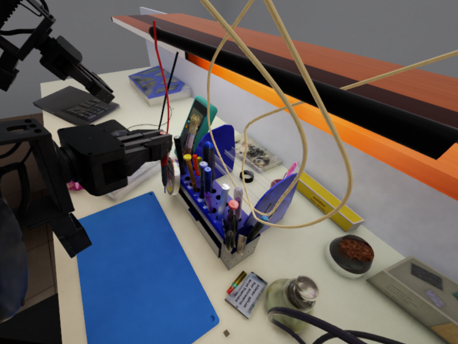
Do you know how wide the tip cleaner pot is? Roughly 3.1 inches.
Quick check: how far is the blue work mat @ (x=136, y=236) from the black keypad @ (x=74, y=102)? Roughly 29.9 inches.
